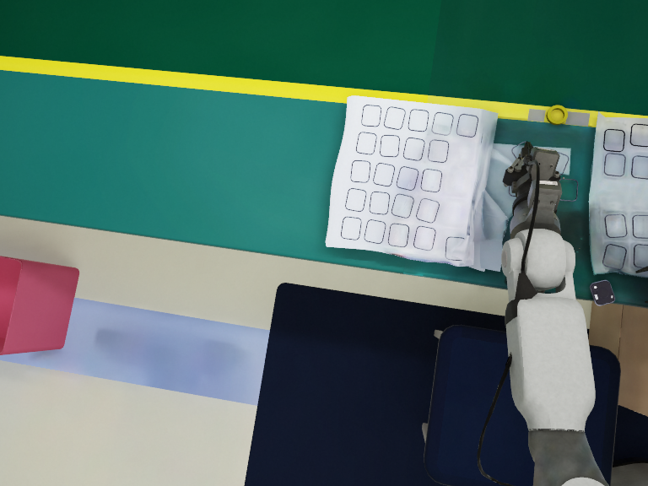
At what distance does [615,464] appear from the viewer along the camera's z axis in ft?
5.039

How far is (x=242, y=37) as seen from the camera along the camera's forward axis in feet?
3.742

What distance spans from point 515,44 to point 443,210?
0.384 meters

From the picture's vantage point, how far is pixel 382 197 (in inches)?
39.26

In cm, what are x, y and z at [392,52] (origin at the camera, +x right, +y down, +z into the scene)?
(14.3, -39.4, 109.0)

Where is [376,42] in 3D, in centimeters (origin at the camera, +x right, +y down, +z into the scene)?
(11.0, -41.8, 109.8)

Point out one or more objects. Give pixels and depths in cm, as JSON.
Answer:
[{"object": "white rectangular sheet", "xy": [607, 202], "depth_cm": 97.8}]

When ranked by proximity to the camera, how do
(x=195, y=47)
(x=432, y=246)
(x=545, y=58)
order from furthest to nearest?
(x=195, y=47)
(x=545, y=58)
(x=432, y=246)

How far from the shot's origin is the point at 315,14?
3.691 feet

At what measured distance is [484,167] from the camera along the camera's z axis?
3.311ft

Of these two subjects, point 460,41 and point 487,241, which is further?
point 460,41

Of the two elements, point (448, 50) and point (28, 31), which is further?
point (28, 31)

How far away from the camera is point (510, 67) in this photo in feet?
3.456

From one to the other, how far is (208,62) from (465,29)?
0.545 metres

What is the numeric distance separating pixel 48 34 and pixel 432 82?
34.53 inches

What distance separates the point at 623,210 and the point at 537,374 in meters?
0.444

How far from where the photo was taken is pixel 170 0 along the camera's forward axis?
3.861 feet

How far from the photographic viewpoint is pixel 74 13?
1205 mm
